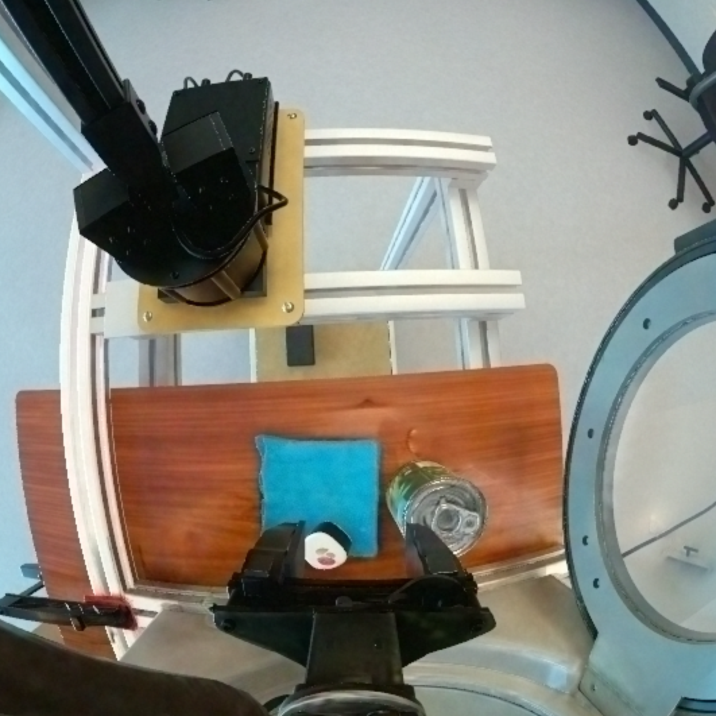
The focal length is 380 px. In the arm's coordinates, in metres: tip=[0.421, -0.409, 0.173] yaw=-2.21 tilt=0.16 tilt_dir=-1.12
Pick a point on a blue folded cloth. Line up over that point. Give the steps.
Blue folded cloth: pixel (341, 473)
Where the gripper would land: (343, 478)
Error right in the picture ≈ -0.002 m
Error up in the picture ≈ 0.005 m
Picture right, in the arm's axes = (cos(yaw), sin(yaw)) = (cos(-2.21), sin(-2.21)) = (-0.597, -0.803)
Picture up, in the arm's axes = (-sin(yaw), cos(yaw)) = (0.803, -0.597)
Move = error right * picture right + error up * picture up = -0.002 * (-0.597, -0.803) + 0.005 * (0.803, -0.597) = (0.005, -0.001) m
New position = tip + move = (0.421, -0.409) + (0.005, -0.001) = (0.426, -0.410) m
Distance to move = sqrt(0.005^2 + (-0.001)^2) = 0.005 m
Already lined up (within 0.02 m)? 0.005 < 0.02, so yes
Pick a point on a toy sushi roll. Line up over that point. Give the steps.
Toy sushi roll: pixel (320, 545)
Where the gripper would land: (343, 478)
Error right in the picture ≈ -0.022 m
Error up in the picture ≈ -0.051 m
Picture right, in the arm's axes = (cos(yaw), sin(yaw)) = (cos(-2.21), sin(-2.21)) = (-0.597, -0.803)
Picture up, in the arm's axes = (-sin(yaw), cos(yaw)) = (0.803, -0.597)
Move = error right * picture right + error up * picture up = -0.022 * (-0.597, -0.803) + (-0.051) * (0.803, -0.597) = (-0.028, 0.048) m
New position = tip + move = (0.421, -0.409) + (-0.028, 0.048) = (0.393, -0.361) m
Distance to move = sqrt((-0.028)^2 + 0.048^2) = 0.056 m
Already lined up (within 0.02 m)? 0.056 >= 0.02, so no
